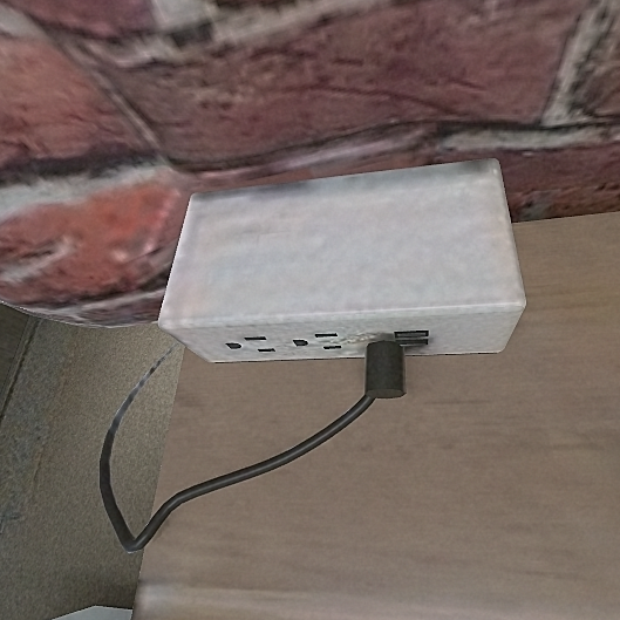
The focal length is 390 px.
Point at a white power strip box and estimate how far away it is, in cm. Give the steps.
Pixel: (315, 244)
Opposite edges: (165, 293), (516, 252)
Apparent size = √((516 - 165)² + (293 - 252)²) = 353 px
Actual size ≈ 13.7 cm
Depth = focal length · actual size / apparent size = 390 · 13.7 / 353 = 15.1 cm
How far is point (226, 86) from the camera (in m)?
0.146
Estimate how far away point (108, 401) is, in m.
1.198
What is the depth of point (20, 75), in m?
0.156
